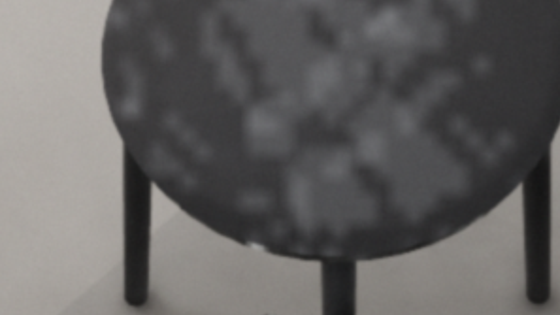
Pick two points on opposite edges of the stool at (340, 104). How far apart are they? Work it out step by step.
Physical size ≈ 30.8 cm
Edges: (104, 81), (558, 127)
Size in pixels = √((558 − 104)² + (127 − 81)²) = 456 px
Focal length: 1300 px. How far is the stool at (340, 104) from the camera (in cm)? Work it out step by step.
Distance = focal length × physical size / size in pixels = 1300 × 30.8 / 456 = 87.8 cm
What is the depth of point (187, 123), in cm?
86.4
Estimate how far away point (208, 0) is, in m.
0.922
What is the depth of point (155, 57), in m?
0.895
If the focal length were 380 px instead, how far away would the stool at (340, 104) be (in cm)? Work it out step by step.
Distance = focal length × physical size / size in pixels = 380 × 30.8 / 456 = 25.7 cm
